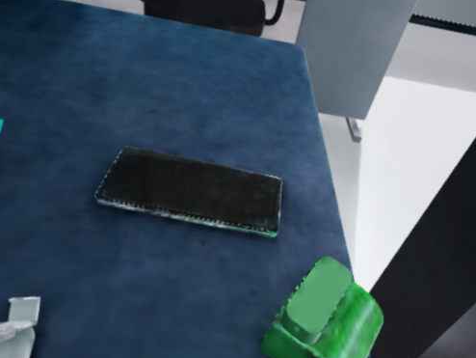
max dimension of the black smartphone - 16 cm
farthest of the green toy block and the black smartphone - the black smartphone
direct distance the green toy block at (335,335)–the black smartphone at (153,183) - 20 cm
